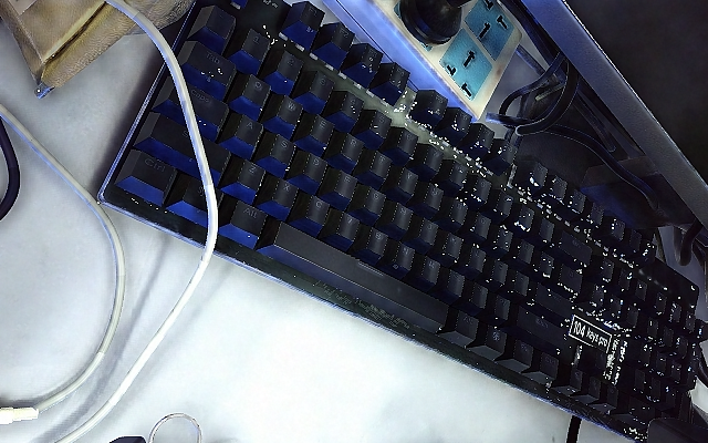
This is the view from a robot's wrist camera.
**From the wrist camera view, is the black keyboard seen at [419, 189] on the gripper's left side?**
No

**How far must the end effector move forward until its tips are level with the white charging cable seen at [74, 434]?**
14.3 centimetres

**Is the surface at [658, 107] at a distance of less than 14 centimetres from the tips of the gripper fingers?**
No

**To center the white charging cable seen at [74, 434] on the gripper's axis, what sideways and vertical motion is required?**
12.0 centimetres left and 7.2 centimetres down

